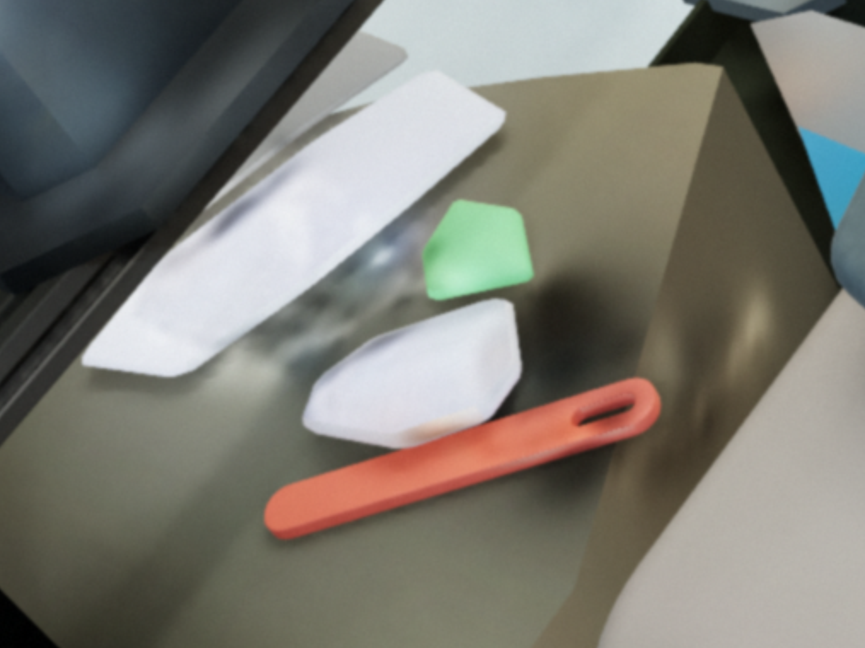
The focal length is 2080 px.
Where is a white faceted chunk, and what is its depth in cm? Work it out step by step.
Pixel: (471, 362)
Edge pixels: (303, 422), (518, 350)
Span in the image = √((518 - 303)² + (422 - 350)²) = 227 px
Real span ≈ 9.5 cm
Depth = focal length · real span / span in the image = 2080 · 9.5 / 227 = 87.0 cm
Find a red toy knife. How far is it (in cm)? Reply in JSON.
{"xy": [551, 428], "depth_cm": 79.1}
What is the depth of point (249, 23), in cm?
55.7
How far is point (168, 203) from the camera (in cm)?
52.9
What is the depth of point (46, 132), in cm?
53.9
